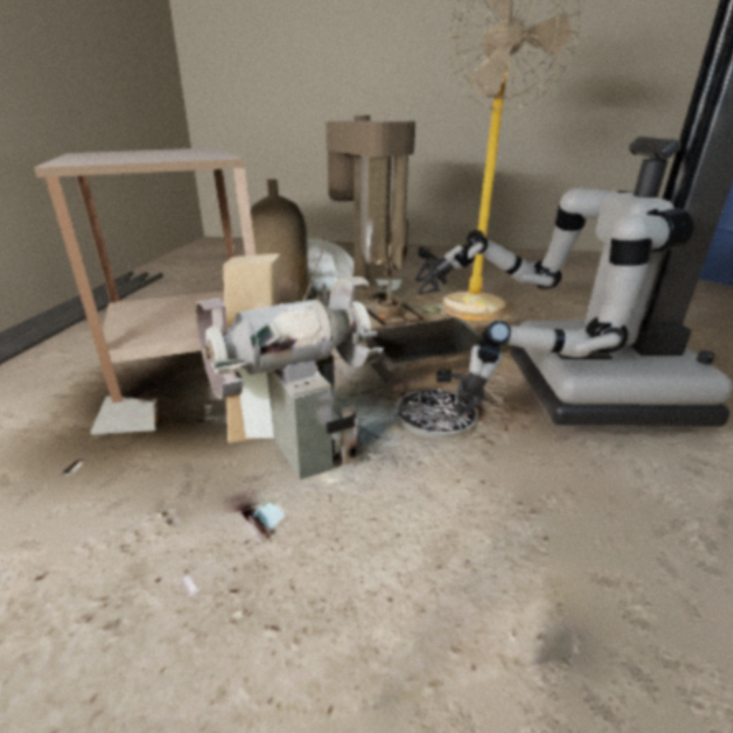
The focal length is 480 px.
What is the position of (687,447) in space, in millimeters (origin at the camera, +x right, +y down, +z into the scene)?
(919, 237, 1450)

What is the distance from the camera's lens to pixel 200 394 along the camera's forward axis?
5.500 ft

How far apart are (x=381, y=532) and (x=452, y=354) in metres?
0.764

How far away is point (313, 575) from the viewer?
1.012m

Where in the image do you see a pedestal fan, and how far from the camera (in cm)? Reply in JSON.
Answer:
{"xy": [506, 42], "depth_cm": 181.2}

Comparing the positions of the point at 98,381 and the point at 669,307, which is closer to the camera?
the point at 669,307

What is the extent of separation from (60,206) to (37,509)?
32.98 inches

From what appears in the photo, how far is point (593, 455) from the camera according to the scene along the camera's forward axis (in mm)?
1406

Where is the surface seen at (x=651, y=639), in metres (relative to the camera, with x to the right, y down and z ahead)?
(0.522, 0.507, 0.911)

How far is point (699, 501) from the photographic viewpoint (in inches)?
49.08

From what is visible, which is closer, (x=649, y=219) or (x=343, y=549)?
(x=343, y=549)

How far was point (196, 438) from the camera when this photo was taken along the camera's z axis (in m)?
1.440

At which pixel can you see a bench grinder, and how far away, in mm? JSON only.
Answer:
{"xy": [297, 326], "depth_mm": 1172}

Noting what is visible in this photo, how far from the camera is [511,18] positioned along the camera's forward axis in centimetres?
185.3

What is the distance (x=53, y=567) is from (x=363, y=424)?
88.8cm

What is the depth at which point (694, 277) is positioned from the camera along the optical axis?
4.702ft

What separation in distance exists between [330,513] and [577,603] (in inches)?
21.95

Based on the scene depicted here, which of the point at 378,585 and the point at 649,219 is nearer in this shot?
the point at 378,585

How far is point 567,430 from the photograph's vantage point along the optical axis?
1.514 meters
